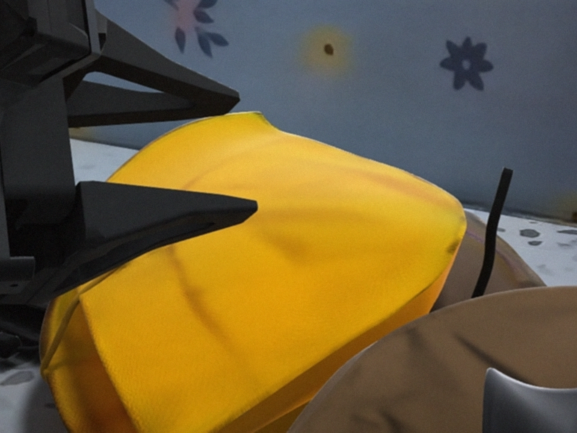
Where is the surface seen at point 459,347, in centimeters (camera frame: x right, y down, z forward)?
(6.9, 5.3, 53.4)

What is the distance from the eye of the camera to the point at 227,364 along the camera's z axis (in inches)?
20.12

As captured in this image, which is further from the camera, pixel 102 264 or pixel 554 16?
pixel 554 16

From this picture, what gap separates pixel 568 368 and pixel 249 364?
13.0 centimetres

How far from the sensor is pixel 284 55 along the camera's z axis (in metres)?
0.98

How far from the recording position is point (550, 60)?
2.954 feet

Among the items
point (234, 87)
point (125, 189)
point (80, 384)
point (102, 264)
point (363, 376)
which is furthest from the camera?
point (234, 87)

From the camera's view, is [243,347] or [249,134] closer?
[243,347]

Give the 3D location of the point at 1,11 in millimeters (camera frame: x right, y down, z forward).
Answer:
(-72, -51, 329)

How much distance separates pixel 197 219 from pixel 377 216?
174mm

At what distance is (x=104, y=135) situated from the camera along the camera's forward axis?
42.16 inches

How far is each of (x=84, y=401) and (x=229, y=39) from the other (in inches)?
20.10

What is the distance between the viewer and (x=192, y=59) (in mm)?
1020

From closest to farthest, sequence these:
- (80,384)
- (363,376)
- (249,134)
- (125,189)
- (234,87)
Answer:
(125,189) < (363,376) < (80,384) < (249,134) < (234,87)

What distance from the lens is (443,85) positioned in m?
0.94

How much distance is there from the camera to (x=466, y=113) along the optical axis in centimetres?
93.2

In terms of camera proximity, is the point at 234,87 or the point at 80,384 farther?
the point at 234,87

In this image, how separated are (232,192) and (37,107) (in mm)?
238

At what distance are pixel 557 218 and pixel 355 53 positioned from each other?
187 millimetres

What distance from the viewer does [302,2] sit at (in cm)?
97.1

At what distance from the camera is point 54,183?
39.0cm

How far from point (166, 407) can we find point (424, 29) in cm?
50.4

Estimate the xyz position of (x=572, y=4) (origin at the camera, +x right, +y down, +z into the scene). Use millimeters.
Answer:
(190, -143, 887)
